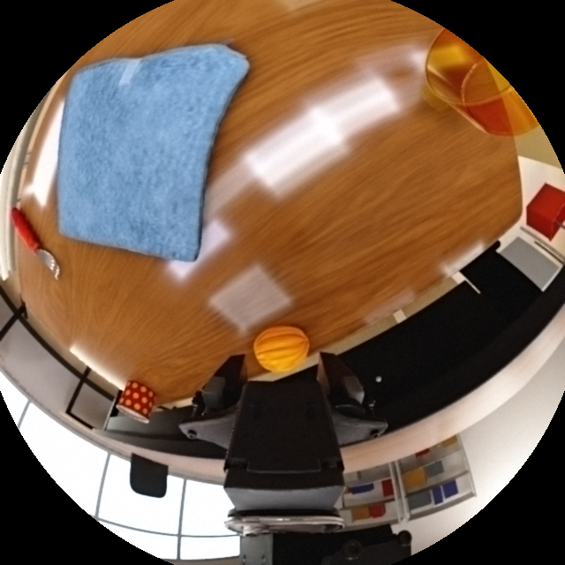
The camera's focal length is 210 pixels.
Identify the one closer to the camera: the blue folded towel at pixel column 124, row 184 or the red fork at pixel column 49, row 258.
The blue folded towel.

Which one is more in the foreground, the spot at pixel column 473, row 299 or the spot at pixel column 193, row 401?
The spot at pixel column 193, row 401.

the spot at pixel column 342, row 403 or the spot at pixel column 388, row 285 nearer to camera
The spot at pixel column 342, row 403.

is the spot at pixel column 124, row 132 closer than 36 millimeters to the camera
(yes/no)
No.

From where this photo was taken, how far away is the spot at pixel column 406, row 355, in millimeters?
182 millimeters.

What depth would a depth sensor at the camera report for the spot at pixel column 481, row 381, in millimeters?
80 millimeters.

